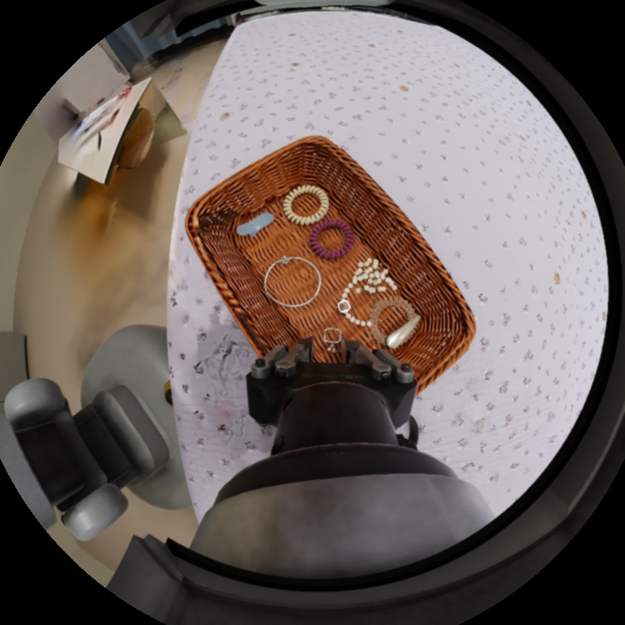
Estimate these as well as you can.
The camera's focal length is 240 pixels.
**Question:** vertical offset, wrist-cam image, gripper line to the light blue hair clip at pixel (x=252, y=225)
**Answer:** Up: 0.122 meters

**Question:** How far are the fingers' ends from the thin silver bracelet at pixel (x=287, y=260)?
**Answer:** 0.097 meters

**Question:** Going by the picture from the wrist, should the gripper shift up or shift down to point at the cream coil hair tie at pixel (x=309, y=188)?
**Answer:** Up

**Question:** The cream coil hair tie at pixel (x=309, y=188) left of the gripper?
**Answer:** Yep

